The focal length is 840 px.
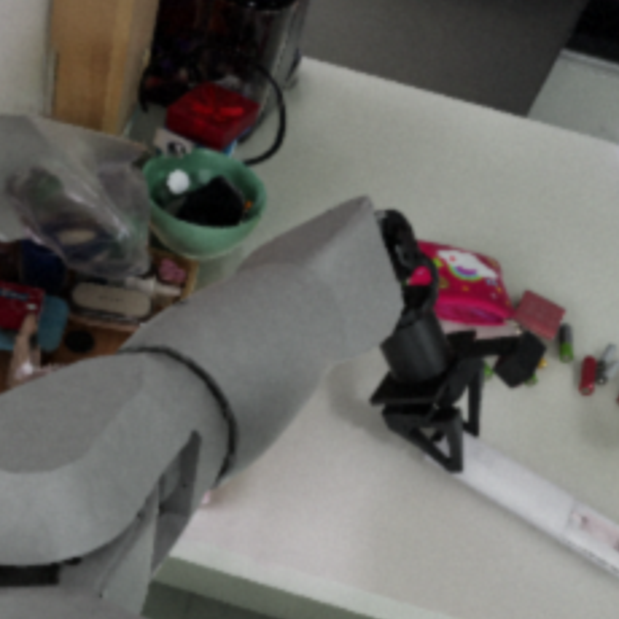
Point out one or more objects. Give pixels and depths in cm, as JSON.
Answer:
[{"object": "milky plastic bag", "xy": [92, 197], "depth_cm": 70.9}]

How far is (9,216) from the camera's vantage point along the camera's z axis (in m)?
0.700

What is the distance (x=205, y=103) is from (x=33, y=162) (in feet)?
0.988

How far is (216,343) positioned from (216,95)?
577 mm

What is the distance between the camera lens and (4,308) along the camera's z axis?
2.372 ft

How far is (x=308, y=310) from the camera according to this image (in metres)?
0.537

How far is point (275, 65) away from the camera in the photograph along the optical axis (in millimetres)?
1035

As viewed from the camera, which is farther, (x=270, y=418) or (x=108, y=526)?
(x=270, y=418)

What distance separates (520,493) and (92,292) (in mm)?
435

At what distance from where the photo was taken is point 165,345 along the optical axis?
454 mm

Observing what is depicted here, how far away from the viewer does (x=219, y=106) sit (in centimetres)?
95.5

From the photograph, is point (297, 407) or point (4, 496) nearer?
point (4, 496)

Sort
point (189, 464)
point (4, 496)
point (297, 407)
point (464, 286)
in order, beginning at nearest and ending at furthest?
point (4, 496), point (189, 464), point (297, 407), point (464, 286)

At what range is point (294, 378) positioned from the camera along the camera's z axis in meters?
0.500

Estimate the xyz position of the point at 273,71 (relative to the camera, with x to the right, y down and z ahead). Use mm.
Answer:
(-47, -294, 1035)

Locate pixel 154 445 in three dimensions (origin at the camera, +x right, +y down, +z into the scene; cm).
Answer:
(-7.2, 6.2, 38.4)

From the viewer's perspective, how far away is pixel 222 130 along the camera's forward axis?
921 mm

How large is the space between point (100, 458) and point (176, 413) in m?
0.064
